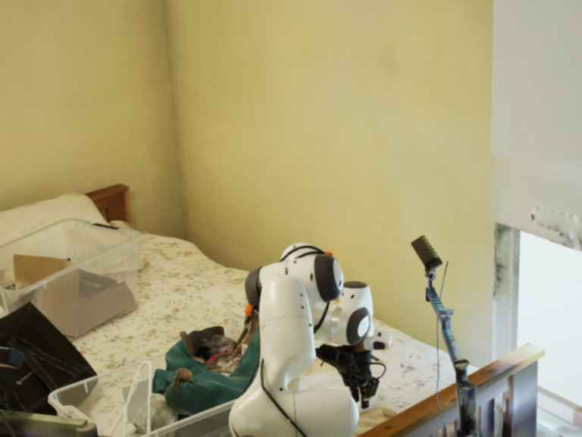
In terms of distance from the camera, does the white plastic hanger at (125, 411) exceed the spot at pixel (302, 160)?
no
Of the spot at pixel (246, 128) and the spot at pixel (249, 396), is the latter farther from the camera?
no
From the white plastic hanger at (125, 411), how far is the spot at pixel (476, 225) (meters)?
1.25m
